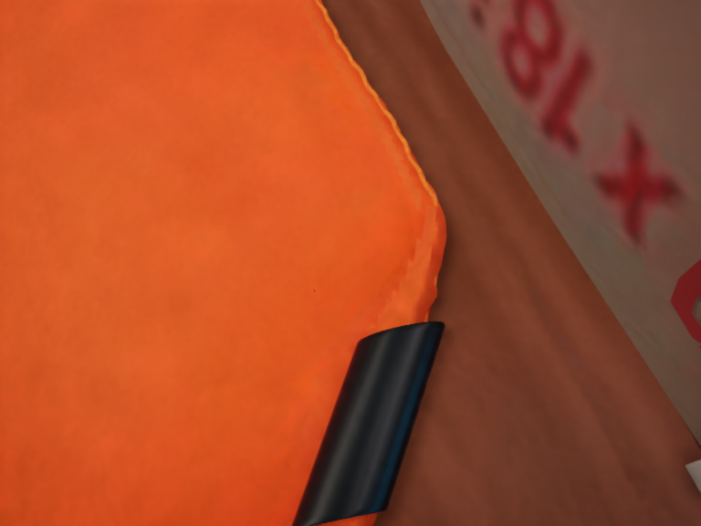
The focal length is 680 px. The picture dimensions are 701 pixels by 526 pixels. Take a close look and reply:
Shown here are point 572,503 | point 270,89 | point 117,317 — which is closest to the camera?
point 572,503

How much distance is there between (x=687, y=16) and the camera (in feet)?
0.387

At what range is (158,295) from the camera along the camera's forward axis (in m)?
0.188

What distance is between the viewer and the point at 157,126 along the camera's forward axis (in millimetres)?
209

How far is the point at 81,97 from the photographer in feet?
0.711

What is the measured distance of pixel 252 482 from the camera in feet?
0.549

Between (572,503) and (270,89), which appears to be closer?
(572,503)

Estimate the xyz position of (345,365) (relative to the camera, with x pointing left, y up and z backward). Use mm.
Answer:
(1, -26, -176)

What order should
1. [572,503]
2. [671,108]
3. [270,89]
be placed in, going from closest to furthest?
[671,108] → [572,503] → [270,89]

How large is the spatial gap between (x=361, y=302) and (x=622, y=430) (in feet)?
0.236

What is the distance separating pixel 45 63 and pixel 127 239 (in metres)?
0.074

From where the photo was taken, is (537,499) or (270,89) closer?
(537,499)

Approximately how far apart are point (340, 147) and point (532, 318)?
0.073m

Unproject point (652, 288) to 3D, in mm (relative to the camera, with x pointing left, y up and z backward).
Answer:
(-69, -6, -157)

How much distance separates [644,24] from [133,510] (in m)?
0.157

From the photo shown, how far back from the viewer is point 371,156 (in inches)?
7.81

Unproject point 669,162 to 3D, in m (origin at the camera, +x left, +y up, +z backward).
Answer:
(-0.063, 0.020, -0.136)

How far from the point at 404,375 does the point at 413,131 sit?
76 mm

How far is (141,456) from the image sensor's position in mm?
173

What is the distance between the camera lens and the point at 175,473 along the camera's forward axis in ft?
0.558

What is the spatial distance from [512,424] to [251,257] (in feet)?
0.269

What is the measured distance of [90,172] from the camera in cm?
20.6
